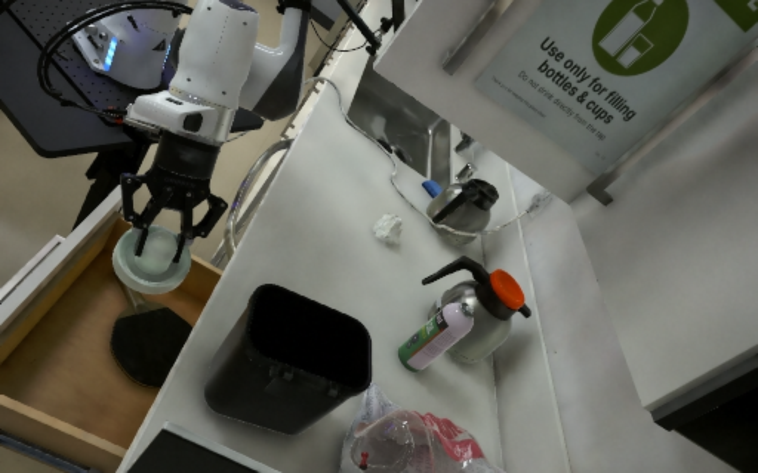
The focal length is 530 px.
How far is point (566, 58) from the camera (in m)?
0.589
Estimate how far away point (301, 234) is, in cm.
111.1
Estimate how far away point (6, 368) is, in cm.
77.0
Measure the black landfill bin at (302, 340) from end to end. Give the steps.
Actual span ≈ 19.4 cm
Endpoints: (225, 339), (356, 396)
Span in the image = √((356 - 225)² + (396 - 339)²) = 143 px
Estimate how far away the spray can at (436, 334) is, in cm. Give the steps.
Actual span ≈ 6.2 cm
Endpoints: (426, 322), (448, 348)
Span in the image = √((448 - 426)² + (348 - 322)²) = 34 px
Distance from the camera = focal length × actual span / span in the image = 530 × 6.2 / 34 = 96.6 cm
